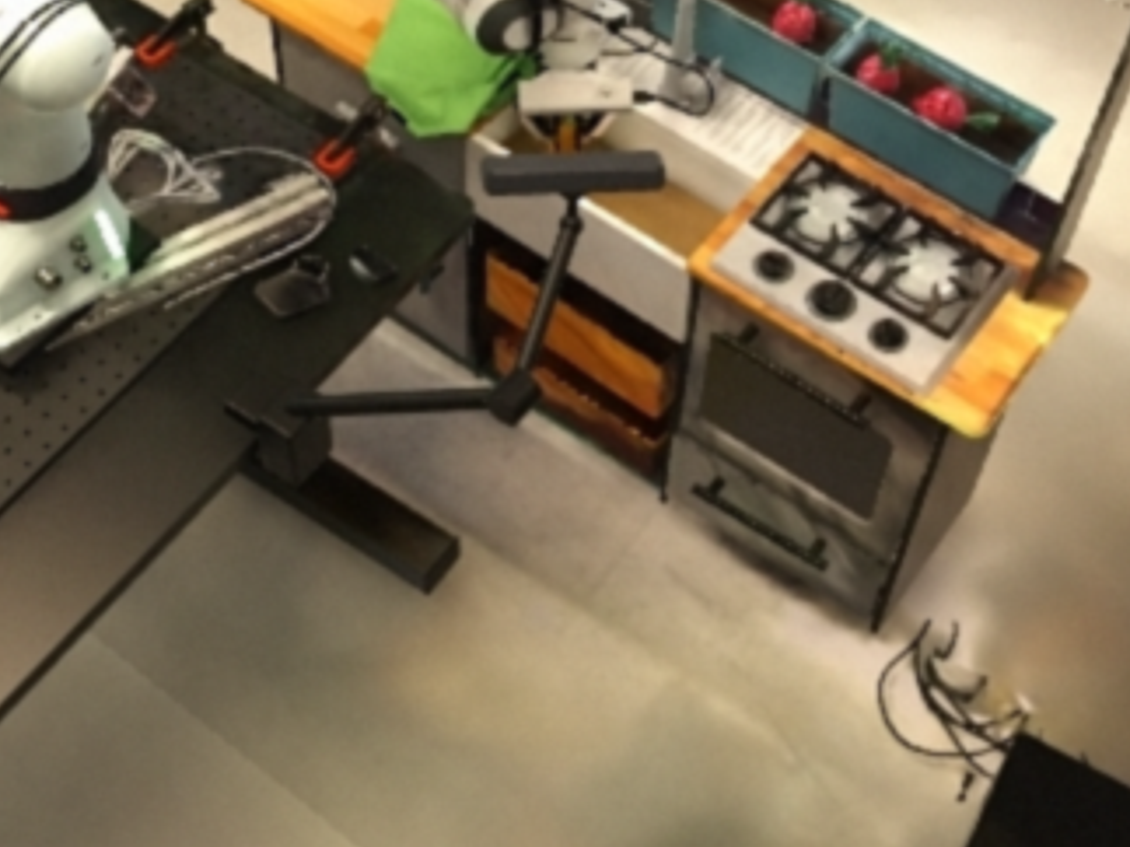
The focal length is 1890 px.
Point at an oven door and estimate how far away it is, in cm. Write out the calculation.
Position in the image: (813, 425)
Edge pixels: (689, 360), (916, 492)
Size in the image = √((916 - 689)² + (492 - 360)²) = 263 px
True size ≈ 33.2 cm
Distance from the camera = focal length × true size / size in the image = 1890 × 33.2 / 263 = 238.6 cm
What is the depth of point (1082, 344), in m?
2.920
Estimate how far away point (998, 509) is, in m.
2.726
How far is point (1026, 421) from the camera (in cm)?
282.3
